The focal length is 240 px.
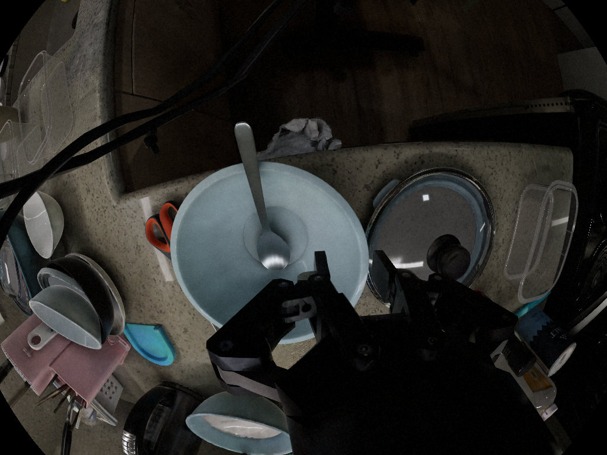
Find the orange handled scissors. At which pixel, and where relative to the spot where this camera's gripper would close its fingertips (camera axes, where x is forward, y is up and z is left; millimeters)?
[164, 218], offset (91, 36, 206)

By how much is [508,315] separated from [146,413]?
0.502 meters

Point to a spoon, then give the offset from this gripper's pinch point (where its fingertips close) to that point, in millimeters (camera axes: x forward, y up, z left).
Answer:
[278, 255], offset (112, -7, 62)

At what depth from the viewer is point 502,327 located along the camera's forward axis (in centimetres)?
7.0

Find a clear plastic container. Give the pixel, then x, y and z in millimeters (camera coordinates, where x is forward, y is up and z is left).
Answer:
(537, 227), at (207, 0, -314)

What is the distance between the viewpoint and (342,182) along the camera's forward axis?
0.258 metres

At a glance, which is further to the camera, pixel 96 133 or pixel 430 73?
pixel 430 73

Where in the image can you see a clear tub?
(55, 132)

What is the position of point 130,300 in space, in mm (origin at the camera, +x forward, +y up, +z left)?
(327, -129, 306)

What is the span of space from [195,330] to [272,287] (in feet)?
1.012

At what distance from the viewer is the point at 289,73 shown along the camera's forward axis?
0.947 metres

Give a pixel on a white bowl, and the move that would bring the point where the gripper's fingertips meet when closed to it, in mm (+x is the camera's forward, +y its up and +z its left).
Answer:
(46, 215), offset (94, 48, 532)

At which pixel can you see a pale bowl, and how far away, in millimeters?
(74, 316), 210 millimeters

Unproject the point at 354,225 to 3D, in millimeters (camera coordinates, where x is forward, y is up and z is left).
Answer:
(188, 2, -41)

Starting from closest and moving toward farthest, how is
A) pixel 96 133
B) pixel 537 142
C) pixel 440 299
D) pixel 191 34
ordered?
pixel 96 133 → pixel 440 299 → pixel 537 142 → pixel 191 34

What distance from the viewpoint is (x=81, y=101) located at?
0.219m

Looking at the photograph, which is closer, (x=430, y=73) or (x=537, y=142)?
(x=537, y=142)

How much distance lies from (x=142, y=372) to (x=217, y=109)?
865 mm

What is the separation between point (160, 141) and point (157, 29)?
301 millimetres

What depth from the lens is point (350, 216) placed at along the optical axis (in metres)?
0.186

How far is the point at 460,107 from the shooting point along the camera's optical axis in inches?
37.43

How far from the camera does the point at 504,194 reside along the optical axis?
0.253 metres

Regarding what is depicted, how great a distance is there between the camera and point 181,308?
12.73 inches
